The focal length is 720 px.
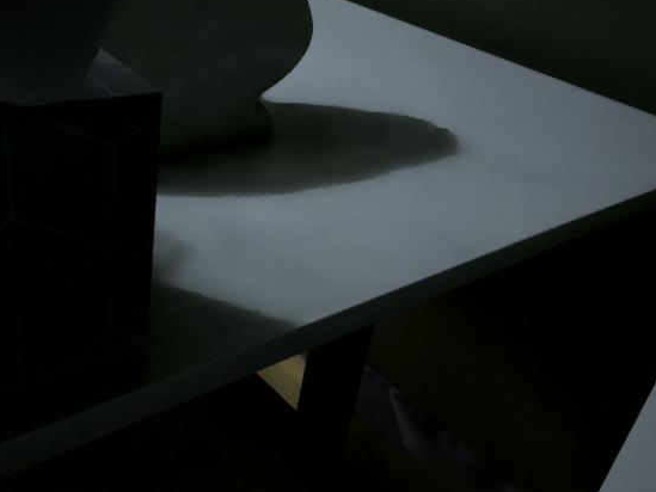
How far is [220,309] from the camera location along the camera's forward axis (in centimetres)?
36.8

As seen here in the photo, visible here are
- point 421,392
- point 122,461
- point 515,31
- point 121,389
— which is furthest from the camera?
point 421,392

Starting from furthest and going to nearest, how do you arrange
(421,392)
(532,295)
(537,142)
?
(421,392), (532,295), (537,142)

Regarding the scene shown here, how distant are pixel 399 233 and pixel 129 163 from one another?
242mm

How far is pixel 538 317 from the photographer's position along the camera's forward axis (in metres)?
1.04

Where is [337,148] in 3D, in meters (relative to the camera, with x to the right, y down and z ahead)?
(0.007, -0.079, 0.582)

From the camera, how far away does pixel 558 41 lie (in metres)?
0.92

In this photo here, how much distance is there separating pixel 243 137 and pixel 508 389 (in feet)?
2.32

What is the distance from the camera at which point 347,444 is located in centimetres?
128.4

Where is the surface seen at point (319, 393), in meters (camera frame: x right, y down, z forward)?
(-0.014, 0.233, 1.132)

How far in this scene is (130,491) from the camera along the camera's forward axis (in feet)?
3.65

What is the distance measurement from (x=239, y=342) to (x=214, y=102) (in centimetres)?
22.3

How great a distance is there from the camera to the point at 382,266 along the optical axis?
0.43 m

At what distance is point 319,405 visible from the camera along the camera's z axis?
1140mm

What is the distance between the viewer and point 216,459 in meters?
1.20

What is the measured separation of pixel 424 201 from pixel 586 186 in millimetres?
158

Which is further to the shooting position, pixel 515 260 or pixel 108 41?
pixel 515 260

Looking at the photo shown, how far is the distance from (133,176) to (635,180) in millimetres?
489

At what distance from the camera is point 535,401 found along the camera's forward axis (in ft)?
3.52

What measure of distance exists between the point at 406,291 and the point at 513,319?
2.265ft

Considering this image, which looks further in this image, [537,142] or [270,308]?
[537,142]

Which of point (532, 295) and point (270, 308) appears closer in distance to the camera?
point (270, 308)

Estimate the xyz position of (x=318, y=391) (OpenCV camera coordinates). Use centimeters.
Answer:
(-1.5, 22.9, 113.3)
